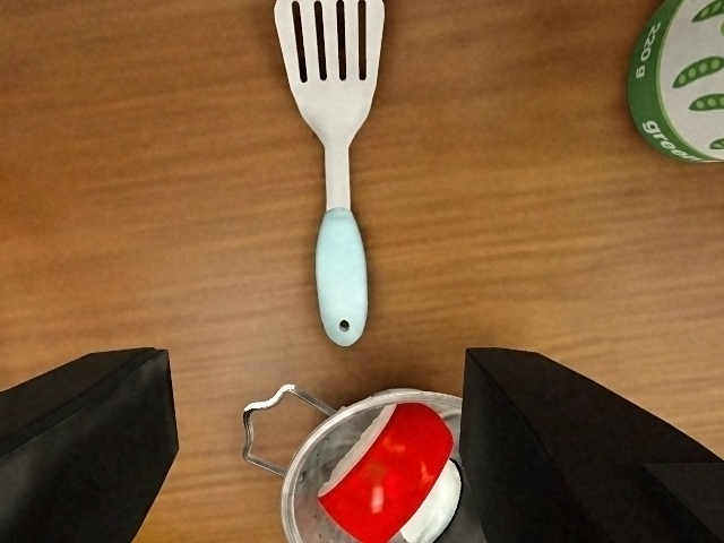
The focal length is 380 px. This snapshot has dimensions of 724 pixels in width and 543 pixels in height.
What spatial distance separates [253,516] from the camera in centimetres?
18.6

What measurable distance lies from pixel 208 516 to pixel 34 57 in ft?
0.68

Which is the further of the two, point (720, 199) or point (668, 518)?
point (720, 199)

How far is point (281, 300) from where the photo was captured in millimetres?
160

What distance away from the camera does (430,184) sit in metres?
0.15

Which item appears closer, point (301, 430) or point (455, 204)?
point (455, 204)

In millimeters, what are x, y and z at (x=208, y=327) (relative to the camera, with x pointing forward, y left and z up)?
(163, 65, -24)

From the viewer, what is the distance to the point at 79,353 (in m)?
0.17

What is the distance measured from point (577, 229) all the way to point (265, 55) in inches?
5.41

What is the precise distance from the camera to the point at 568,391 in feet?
0.16

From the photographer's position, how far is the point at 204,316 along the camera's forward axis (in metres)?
0.16

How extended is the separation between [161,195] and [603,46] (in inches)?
6.87

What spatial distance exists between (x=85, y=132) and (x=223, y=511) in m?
0.18

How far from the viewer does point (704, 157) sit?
0.14 metres

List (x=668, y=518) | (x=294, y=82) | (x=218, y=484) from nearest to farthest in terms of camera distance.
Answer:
(x=668, y=518) < (x=294, y=82) < (x=218, y=484)

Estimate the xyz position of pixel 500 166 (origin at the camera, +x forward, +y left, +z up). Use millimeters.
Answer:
(148, -54, 41)

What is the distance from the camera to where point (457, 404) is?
132mm
